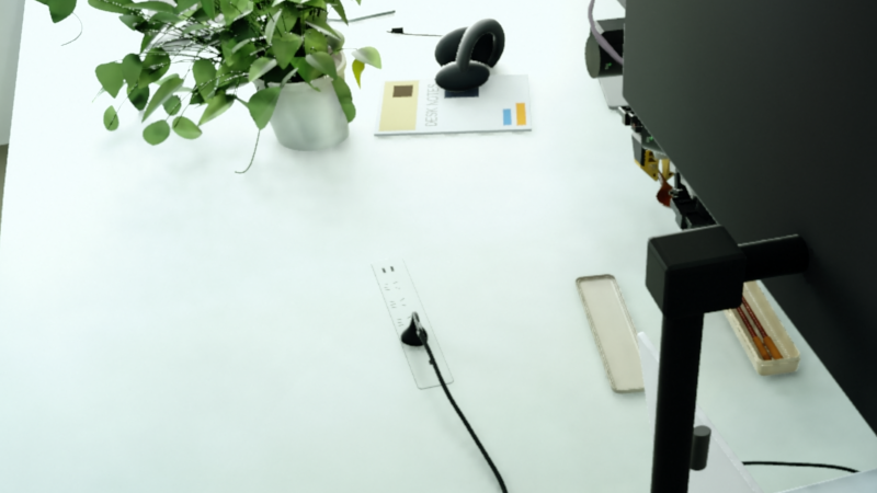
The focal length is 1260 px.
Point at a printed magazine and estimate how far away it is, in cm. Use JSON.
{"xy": [434, 112], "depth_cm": 211.1}
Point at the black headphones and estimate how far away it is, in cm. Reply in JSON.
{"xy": [469, 46], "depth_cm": 212.5}
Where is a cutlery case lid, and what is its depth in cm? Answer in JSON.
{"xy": [613, 312], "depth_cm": 163.5}
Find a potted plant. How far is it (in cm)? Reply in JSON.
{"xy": [306, 58], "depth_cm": 194.4}
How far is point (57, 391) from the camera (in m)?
1.637
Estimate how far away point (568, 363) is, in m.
1.570
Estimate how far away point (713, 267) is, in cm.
74.9
